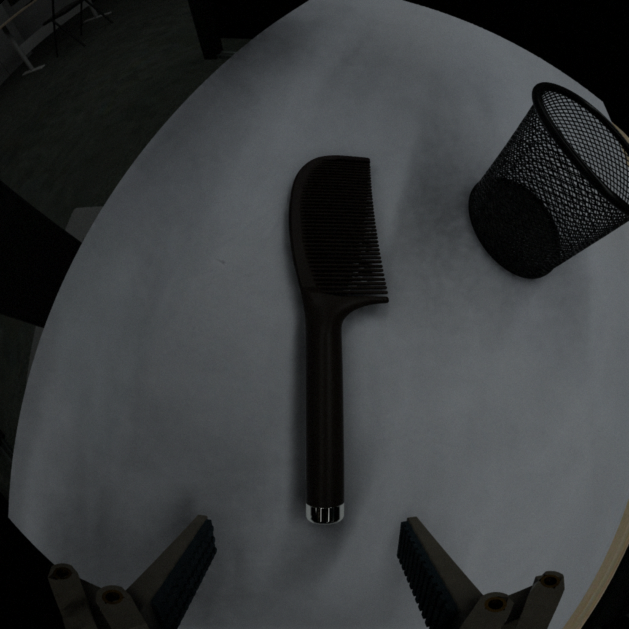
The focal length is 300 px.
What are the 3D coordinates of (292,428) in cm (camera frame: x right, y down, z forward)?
(-1.2, 5.9, 15.1)

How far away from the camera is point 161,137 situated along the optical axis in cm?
19.7

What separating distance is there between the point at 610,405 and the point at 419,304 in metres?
0.187

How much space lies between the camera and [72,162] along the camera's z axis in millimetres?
984

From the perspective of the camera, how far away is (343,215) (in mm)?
172

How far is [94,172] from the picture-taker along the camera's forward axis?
3.139ft

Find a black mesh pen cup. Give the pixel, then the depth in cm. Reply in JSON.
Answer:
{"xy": [494, 206], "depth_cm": 18.3}

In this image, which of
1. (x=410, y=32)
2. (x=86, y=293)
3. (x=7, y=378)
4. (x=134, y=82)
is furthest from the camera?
(x=134, y=82)

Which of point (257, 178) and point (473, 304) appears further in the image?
point (257, 178)

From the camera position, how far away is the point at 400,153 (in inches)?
7.63

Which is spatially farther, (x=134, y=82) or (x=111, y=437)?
(x=134, y=82)

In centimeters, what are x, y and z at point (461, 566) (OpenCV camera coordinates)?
(9.2, 15.7, 12.7)

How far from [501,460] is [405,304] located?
0.114m

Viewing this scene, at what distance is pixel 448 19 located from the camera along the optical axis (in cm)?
27.1

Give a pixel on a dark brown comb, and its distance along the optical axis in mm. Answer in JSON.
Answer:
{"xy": [313, 211], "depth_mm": 172}

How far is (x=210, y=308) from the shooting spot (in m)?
0.166

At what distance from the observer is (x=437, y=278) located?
0.171 m

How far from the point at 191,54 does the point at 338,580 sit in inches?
79.77

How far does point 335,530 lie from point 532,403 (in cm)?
14.1
